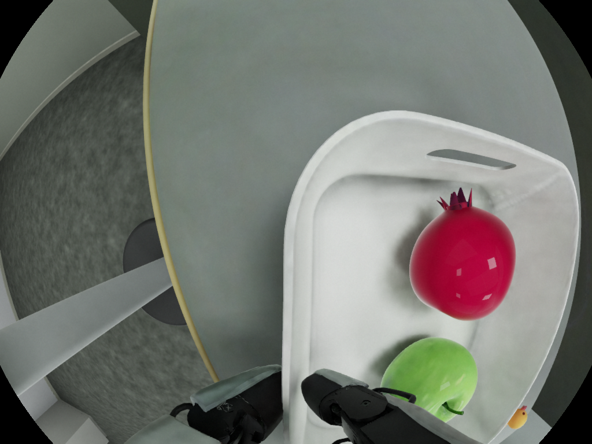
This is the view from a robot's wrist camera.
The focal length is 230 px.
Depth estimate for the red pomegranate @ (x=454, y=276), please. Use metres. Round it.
0.10 metres

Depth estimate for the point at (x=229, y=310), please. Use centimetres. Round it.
16 centimetres

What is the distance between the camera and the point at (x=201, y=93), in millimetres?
151 millimetres

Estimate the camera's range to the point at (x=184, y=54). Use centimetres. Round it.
15 centimetres

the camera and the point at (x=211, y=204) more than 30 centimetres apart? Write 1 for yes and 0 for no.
0

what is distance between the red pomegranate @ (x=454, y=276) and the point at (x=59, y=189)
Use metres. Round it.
1.89 metres

